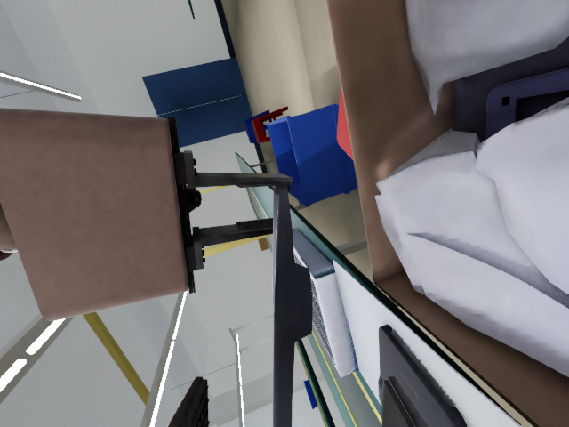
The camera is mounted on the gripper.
Q: Identify the one closer to the camera: the surface at (436, 371) or the surface at (376, 31).
A: The surface at (436, 371)
Q: Estimate the camera's range to the surface at (351, 135).
A: Roughly 31.5cm
Q: Please identify which of the surface at (412, 391) and the surface at (476, 176) is nearest the camera.
A: The surface at (476, 176)
Q: Find out if the surface at (315, 157) is farther than 300cm from the camera
Write 1 for yes and 0 for no.
A: 0
Q: Tell me the distance from the viewpoint to the surface at (175, 204).
A: Roughly 17.8cm
Q: how far is the surface at (476, 176) from the surface at (436, 371) in real life
A: Roughly 20.4cm
